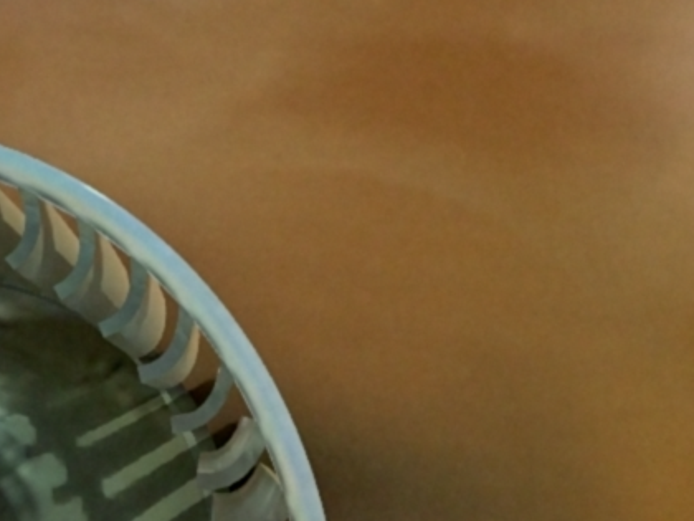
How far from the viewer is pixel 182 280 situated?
0.393 feet

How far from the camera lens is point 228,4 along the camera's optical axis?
0.20 meters

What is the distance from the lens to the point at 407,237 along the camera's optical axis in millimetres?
193

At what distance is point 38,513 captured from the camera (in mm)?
135

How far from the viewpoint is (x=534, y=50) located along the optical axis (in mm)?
205

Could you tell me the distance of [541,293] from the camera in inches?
7.69

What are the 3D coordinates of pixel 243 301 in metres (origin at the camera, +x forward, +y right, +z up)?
(0.184, -0.024, -0.009)

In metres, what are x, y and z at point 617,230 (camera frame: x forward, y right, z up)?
(0.200, 0.056, 0.006)

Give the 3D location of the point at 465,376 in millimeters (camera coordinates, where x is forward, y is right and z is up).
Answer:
(189, 24, -25)

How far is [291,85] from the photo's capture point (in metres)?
0.20

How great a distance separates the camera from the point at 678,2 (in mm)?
212

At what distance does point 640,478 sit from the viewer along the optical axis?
0.629 feet
